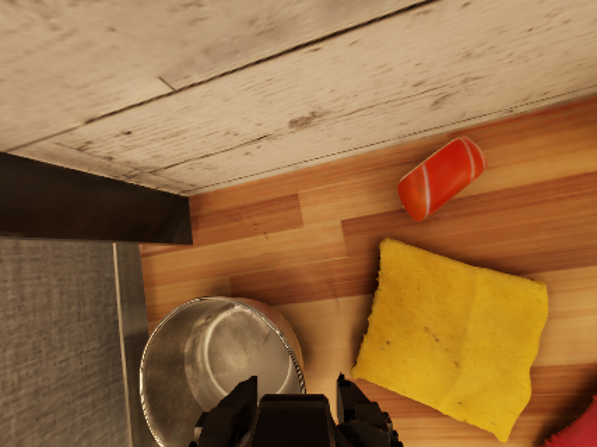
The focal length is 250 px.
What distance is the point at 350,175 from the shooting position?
19.4 centimetres

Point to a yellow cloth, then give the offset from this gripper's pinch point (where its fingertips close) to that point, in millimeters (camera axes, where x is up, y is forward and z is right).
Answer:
[455, 355], offset (22, -2, 102)

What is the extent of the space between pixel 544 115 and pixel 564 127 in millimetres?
14

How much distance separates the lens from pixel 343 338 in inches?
7.39

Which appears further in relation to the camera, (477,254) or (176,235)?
(176,235)

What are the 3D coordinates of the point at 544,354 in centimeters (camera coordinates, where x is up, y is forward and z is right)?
(-8.5, 15.6, 16.0)

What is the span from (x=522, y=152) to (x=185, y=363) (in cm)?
29.8

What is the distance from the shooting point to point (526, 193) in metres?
0.16

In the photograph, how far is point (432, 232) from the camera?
0.18 meters

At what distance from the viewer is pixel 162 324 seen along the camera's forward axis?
6.88 inches

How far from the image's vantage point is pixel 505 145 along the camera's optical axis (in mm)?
168

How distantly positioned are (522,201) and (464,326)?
0.09m

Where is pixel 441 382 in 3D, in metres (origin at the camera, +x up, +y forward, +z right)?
(-0.104, 0.159, 0.094)

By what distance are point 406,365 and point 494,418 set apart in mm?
58

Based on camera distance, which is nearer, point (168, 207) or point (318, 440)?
point (318, 440)

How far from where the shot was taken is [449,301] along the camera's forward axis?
16.1cm

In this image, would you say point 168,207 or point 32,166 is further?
point 168,207

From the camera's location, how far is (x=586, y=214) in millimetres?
154
